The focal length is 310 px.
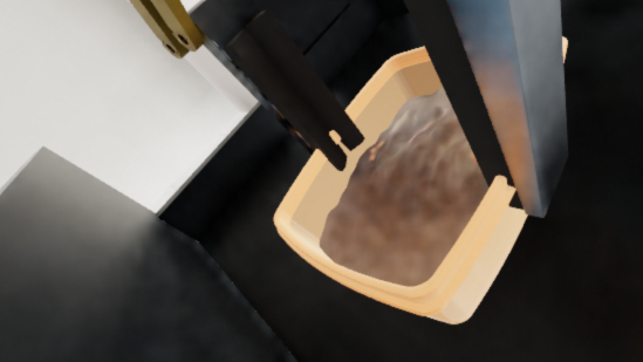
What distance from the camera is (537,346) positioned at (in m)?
0.130

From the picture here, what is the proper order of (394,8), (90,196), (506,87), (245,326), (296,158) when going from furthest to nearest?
1. (394,8)
2. (296,158)
3. (90,196)
4. (245,326)
5. (506,87)

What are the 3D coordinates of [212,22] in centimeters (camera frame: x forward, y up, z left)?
(10.3, 5.3, 3.5)

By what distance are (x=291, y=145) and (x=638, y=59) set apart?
318mm

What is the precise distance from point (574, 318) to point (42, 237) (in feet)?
0.739

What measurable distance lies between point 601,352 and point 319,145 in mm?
141

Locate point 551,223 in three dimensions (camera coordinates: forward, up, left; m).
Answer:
(0.154, -0.022, -0.123)

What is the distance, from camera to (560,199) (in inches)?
6.23

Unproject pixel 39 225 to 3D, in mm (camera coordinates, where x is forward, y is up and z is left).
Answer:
(142, -18, 119)

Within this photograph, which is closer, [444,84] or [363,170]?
[444,84]

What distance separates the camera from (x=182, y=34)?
10.2cm

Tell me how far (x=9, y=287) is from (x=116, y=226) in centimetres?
13.1

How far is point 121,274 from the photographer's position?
0.150 metres

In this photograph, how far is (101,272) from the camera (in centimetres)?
13.9

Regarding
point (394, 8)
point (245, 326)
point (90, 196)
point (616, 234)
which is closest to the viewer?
point (616, 234)

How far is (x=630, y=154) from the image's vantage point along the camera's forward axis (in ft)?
0.491

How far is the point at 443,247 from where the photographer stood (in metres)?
0.095

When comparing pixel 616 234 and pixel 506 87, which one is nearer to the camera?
pixel 506 87

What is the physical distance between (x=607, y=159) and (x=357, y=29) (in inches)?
14.59

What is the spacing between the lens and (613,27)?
0.203 meters

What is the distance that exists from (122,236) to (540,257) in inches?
9.53

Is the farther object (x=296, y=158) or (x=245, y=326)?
(x=296, y=158)

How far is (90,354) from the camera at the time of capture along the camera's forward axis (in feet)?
0.293
